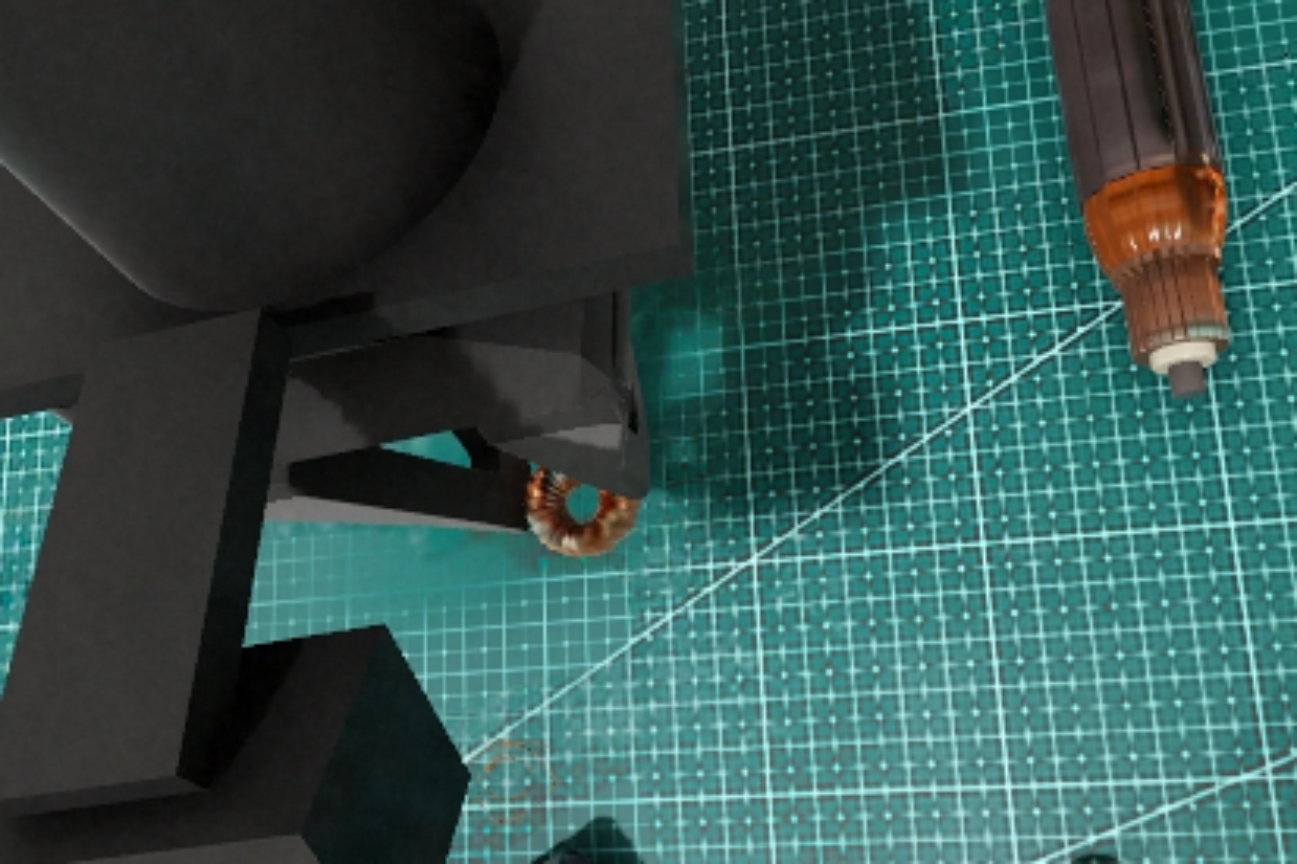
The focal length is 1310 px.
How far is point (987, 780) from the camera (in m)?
0.27
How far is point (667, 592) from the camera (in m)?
0.29
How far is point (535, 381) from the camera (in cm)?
16.6
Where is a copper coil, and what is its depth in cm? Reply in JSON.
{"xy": [620, 519], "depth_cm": 24.4}
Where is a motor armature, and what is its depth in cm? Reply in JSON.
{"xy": [1135, 1], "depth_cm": 26.6}
